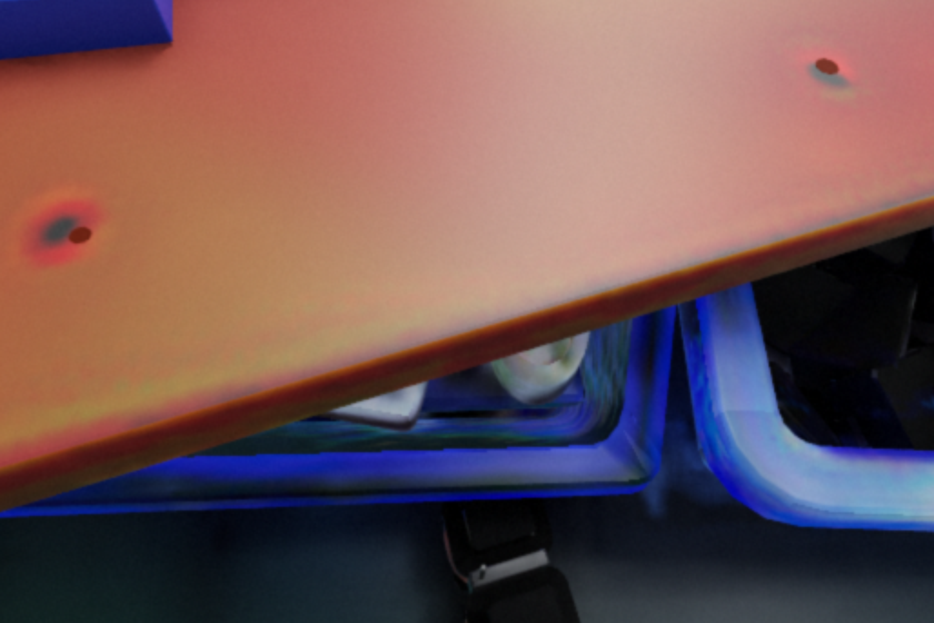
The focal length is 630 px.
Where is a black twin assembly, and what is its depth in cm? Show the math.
Position in the image: (500, 542)
Endpoints: (467, 597), (564, 575)
Size in pixels = sqrt((564 - 467)**2 + (597 - 575)**2) = 99 px
True size ~ 2.8 cm
Depth = focal length * true size / size in pixels = 630 * 2.8 / 99 = 17.8 cm
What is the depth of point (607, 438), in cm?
15.5
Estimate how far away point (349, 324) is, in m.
0.074
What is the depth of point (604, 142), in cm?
9.4
